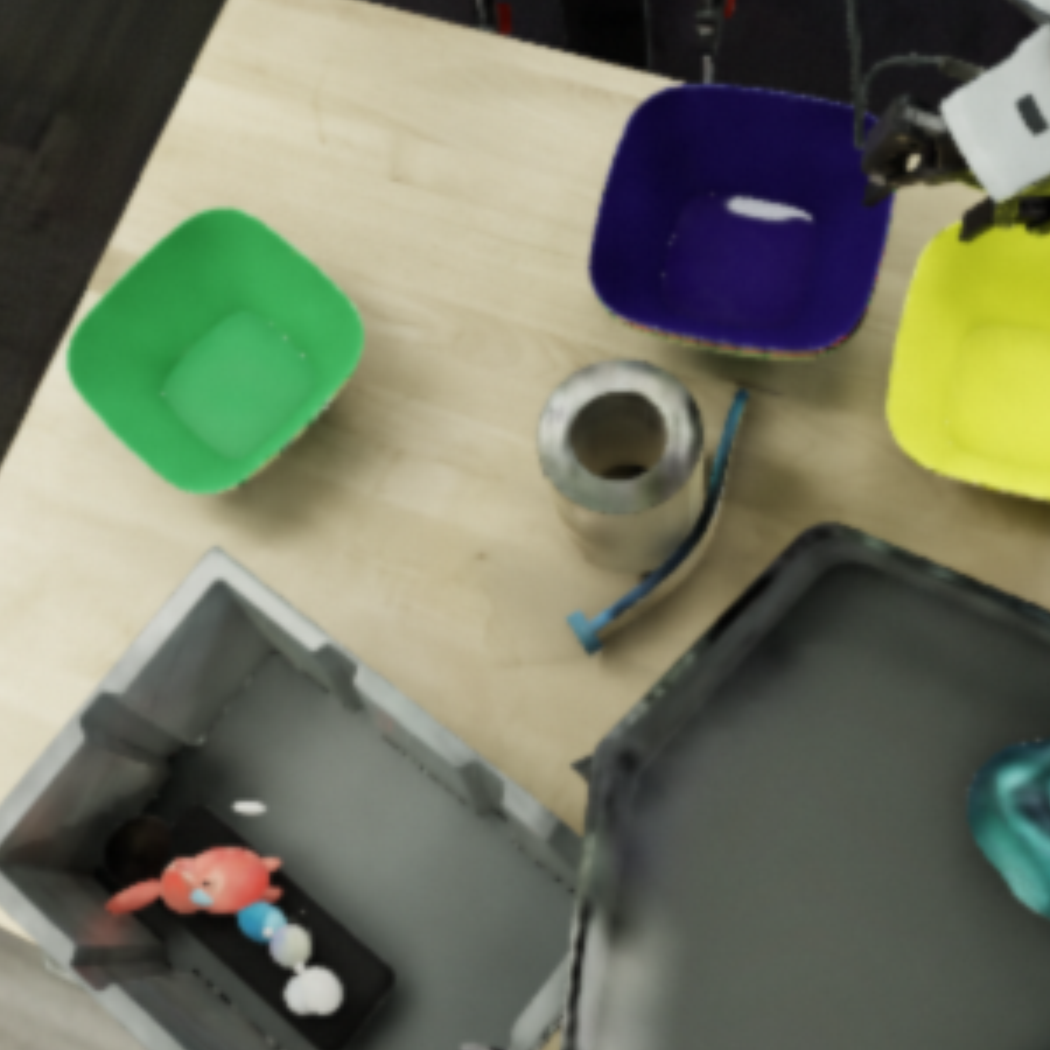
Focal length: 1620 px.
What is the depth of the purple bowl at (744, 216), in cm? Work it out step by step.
Actual size: about 19.9 cm
Edge pixels: (605, 189), (885, 244)
Apparent size = sqrt((885 - 605)^2 + (244 - 189)^2) = 285 px
Depth = focal length * actual size / apparent size = 1620 * 19.9 / 285 = 113.1 cm
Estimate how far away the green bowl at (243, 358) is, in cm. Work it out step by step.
Actual size: about 19.9 cm
Edge pixels: (123, 443), (307, 259)
Apparent size = sqrt((307 - 123)^2 + (443 - 259)^2) = 260 px
Depth = focal length * actual size / apparent size = 1620 * 19.9 / 260 = 124.0 cm
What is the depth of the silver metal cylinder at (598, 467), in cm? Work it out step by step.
Actual size: about 10.2 cm
Edge pixels: (542, 467), (702, 467)
Apparent size = 702 - 542 = 160 px
Depth = focal length * actual size / apparent size = 1620 * 10.2 / 160 = 103.3 cm
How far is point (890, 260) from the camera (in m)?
1.215
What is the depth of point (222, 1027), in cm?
108.0
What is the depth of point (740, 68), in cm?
225.9
